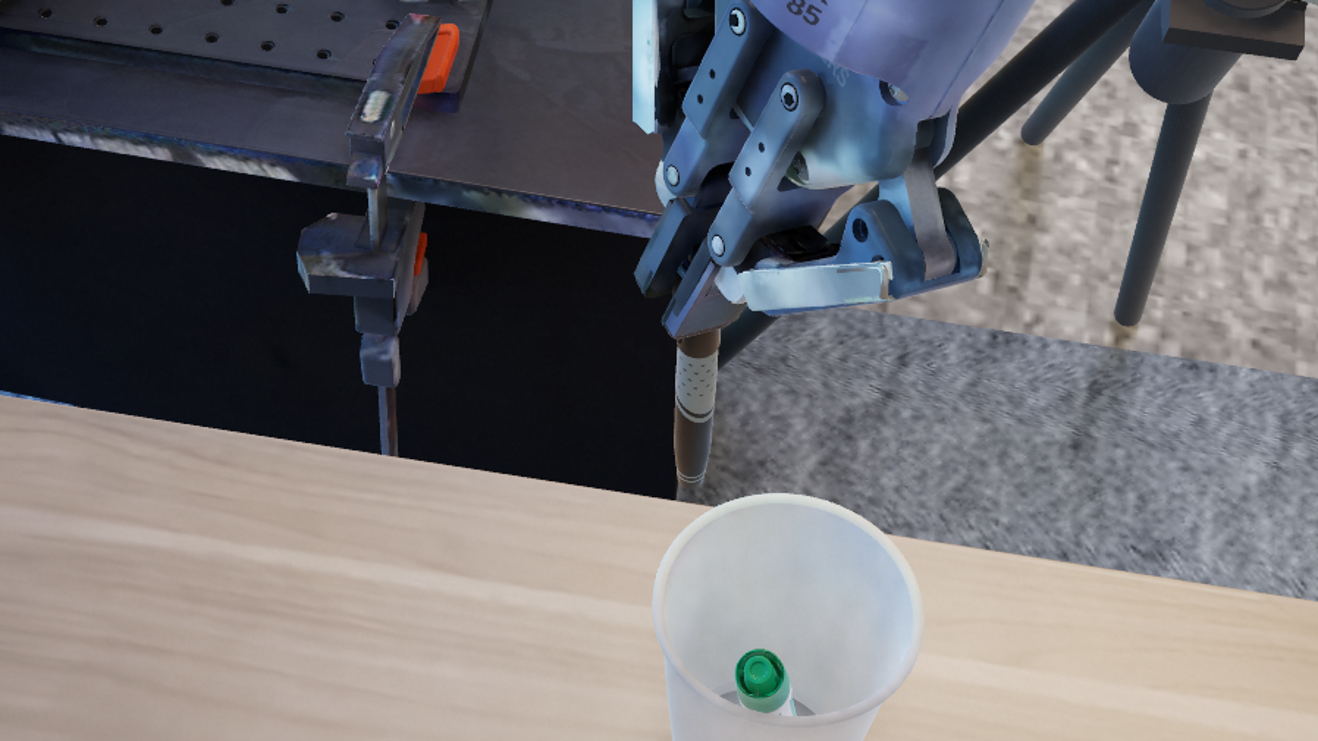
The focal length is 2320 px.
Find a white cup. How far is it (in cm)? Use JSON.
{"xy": [772, 589], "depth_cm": 81.8}
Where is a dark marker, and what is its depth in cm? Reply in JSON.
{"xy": [692, 468], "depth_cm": 70.7}
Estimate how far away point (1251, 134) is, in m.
2.147
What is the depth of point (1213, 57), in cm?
109.8
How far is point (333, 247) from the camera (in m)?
1.029
